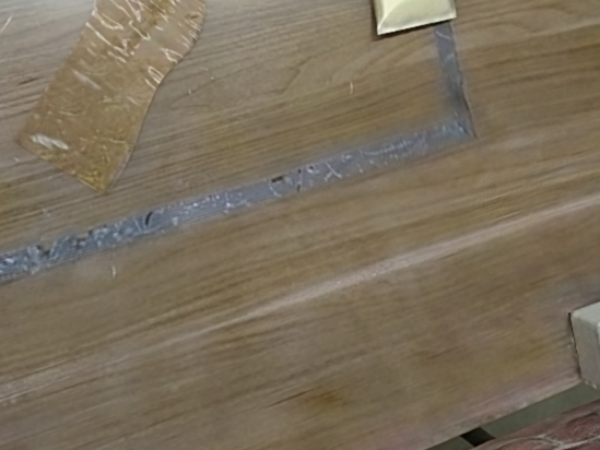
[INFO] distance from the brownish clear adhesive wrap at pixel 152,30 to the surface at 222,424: 333 mm
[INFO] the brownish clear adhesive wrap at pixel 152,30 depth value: 652 mm
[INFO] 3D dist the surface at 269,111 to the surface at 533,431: 431 mm
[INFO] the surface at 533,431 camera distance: 851 mm
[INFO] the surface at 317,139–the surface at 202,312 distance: 176 mm
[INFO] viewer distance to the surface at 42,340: 660 mm
